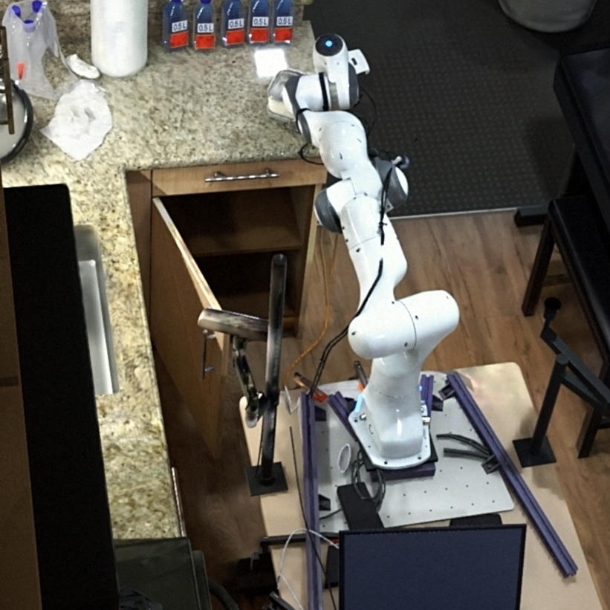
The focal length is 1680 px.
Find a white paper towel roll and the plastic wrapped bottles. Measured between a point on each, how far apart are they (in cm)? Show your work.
White paper towel roll: pixel (126, 10), depth ≈ 427.1 cm
Plastic wrapped bottles: pixel (29, 73), depth ≈ 433.5 cm
Difference in the image plane ≈ 30.1 cm
Depth difference = 433.5 - 427.1 = 6.4 cm
Distance = √(difference in the image plane² + depth difference²) = √(30.1² + 6.4²) = 30.8 cm
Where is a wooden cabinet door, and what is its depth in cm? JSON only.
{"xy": [171, 331], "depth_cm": 461.9}
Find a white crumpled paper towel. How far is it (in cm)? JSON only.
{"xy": [67, 116], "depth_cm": 432.5}
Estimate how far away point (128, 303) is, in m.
3.96
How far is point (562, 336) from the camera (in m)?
5.17
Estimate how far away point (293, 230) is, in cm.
473.8
